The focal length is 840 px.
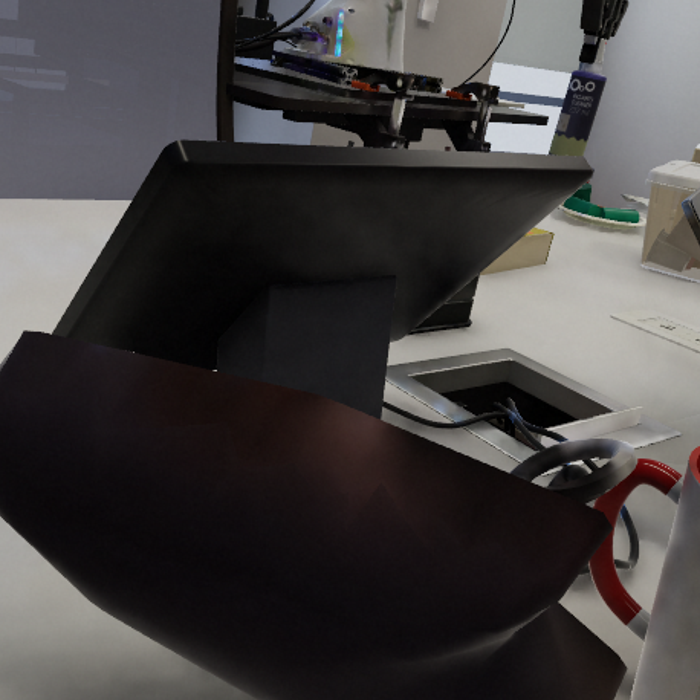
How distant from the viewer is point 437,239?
0.435 meters

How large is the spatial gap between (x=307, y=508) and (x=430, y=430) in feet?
1.168

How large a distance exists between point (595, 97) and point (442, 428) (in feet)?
2.849

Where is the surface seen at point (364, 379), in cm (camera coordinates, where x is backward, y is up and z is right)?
(-45.5, -1.6, 0.7)

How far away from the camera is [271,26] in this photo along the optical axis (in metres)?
1.839

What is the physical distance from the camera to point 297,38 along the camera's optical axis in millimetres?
1376

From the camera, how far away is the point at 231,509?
21.4cm

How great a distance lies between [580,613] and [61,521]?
26.6 cm

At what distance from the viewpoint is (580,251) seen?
46.69 inches

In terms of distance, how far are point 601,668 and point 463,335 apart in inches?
20.23

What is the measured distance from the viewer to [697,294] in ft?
3.489

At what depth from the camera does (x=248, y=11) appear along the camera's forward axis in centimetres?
259.0

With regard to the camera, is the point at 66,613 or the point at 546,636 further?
the point at 66,613

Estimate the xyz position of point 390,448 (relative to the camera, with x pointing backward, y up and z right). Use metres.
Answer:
(-0.220, -0.025, 0.010)

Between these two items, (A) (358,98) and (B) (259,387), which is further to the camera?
(A) (358,98)

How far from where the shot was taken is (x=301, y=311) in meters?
0.410

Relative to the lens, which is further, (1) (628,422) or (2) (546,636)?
(1) (628,422)
